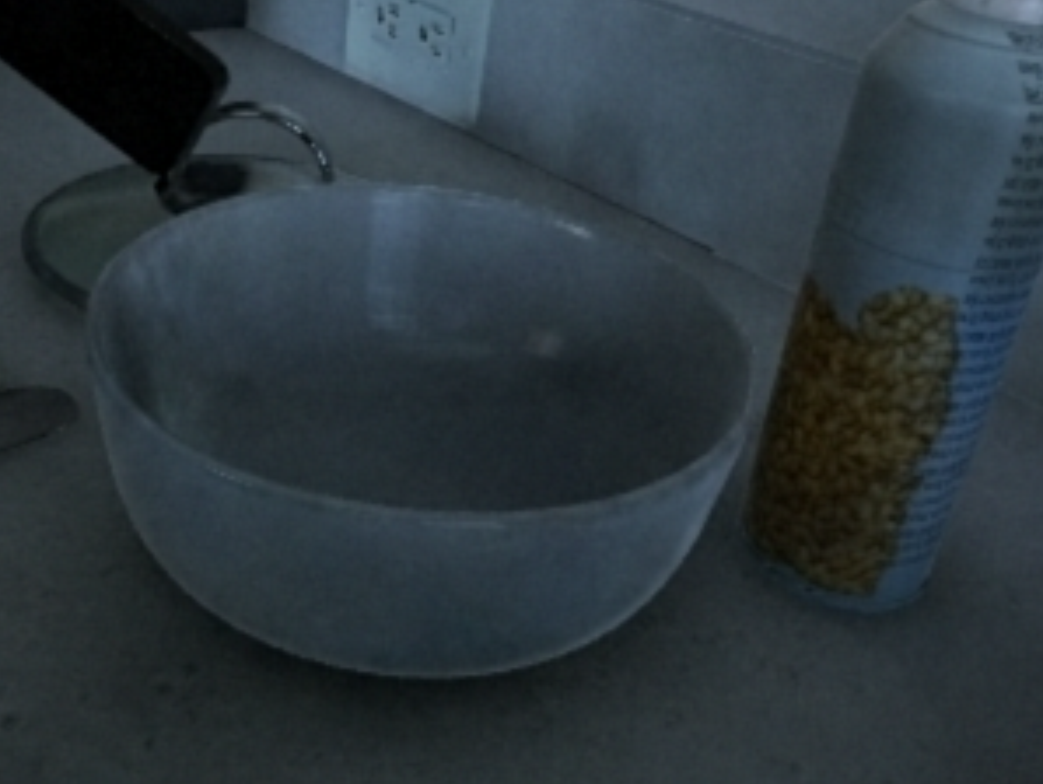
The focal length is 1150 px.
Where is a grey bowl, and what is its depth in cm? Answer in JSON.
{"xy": [397, 428], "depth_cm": 36.7}
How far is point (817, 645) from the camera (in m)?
0.309
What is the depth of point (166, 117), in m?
0.180
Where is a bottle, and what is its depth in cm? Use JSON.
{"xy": [981, 117], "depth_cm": 26.0}
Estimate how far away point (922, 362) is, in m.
0.288
